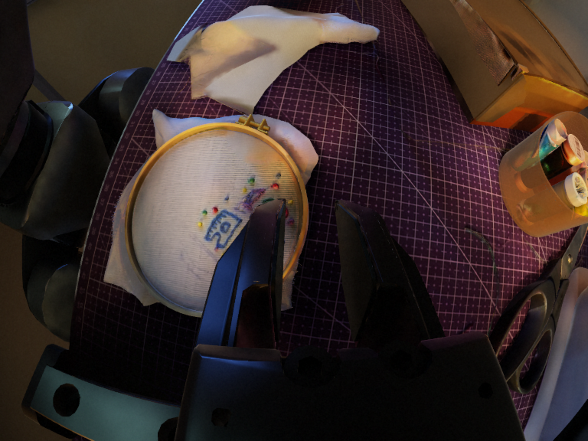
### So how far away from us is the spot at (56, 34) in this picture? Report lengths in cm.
Estimated at 47.6 cm.

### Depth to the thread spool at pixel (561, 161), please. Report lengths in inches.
Looks like 4.1 in.

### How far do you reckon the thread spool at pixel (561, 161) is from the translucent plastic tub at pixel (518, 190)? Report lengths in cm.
Just about 3.6 cm.

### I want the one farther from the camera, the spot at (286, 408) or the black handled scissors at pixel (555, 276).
It would be the black handled scissors at pixel (555, 276).

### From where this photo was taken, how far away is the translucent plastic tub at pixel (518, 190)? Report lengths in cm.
The depth is 13.0 cm.

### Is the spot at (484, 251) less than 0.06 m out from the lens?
no

